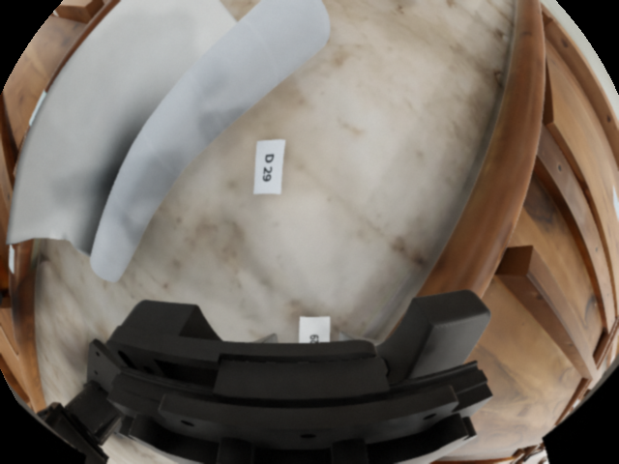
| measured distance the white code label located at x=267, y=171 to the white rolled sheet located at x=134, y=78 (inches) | 5 |
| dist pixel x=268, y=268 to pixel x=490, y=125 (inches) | 9 |
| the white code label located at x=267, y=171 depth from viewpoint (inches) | 6 |
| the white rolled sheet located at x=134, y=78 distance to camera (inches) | 4 |
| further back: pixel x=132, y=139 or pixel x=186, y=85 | pixel x=132, y=139 |
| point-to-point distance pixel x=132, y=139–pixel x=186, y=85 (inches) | 3 |
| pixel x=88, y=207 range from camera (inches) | 4 |
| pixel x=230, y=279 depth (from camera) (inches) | 6 |
